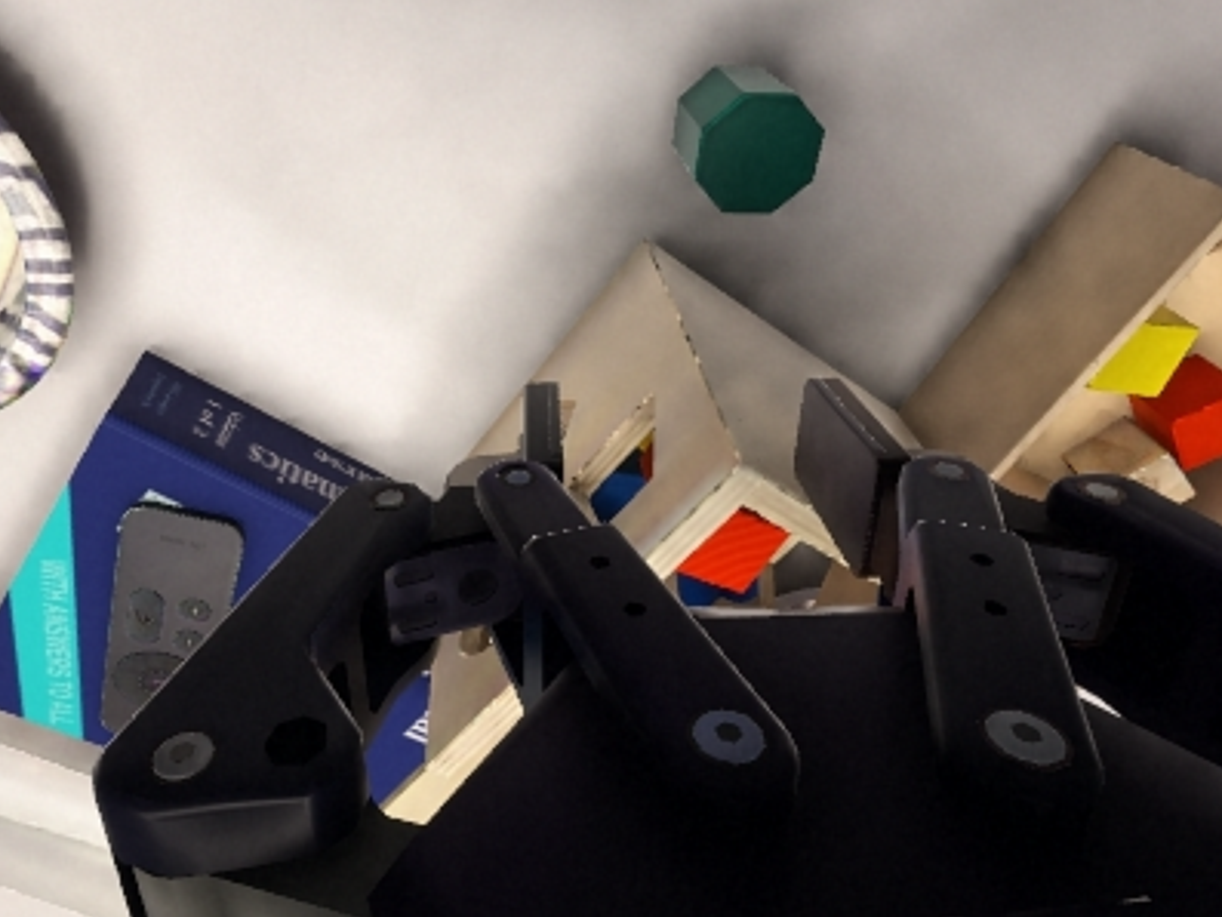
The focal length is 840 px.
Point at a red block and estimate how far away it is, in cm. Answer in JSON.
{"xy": [1220, 423], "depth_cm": 32.5}
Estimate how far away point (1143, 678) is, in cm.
11.4
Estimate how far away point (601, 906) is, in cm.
6.4
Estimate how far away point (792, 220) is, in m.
0.31
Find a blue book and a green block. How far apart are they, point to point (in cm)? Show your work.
Blue book: pixel (38, 675), depth ≈ 36.6 cm
Green block: pixel (752, 170), depth ≈ 26.0 cm
Difference across the image ≈ 33.8 cm
Depth difference = 36.6 - 26.0 = 10.6 cm
Straight-line distance = √(difference across the image² + depth difference²) = √(33.8² + 10.6²) = 35.4 cm
